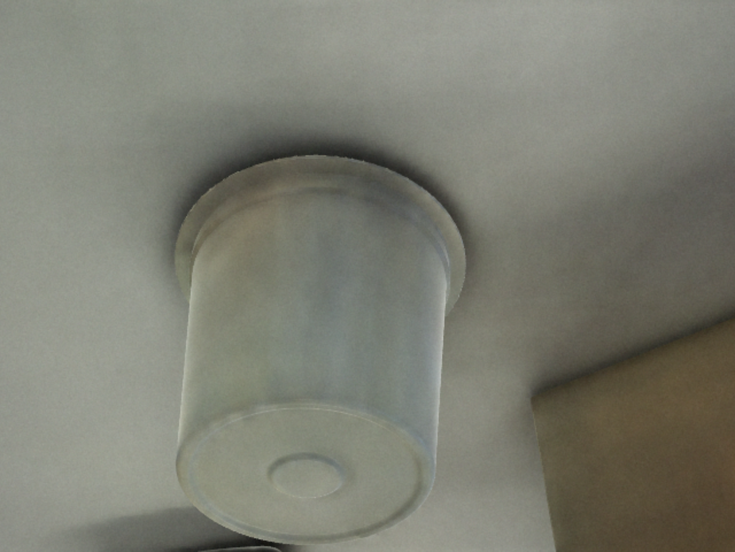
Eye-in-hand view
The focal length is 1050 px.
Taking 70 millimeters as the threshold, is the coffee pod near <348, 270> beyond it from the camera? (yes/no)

yes

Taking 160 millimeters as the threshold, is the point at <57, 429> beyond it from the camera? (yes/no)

yes

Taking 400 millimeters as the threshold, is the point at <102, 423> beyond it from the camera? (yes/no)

no

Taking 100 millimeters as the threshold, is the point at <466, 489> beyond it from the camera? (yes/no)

yes

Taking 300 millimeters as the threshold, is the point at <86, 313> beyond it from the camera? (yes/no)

no

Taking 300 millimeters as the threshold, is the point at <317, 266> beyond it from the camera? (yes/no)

no

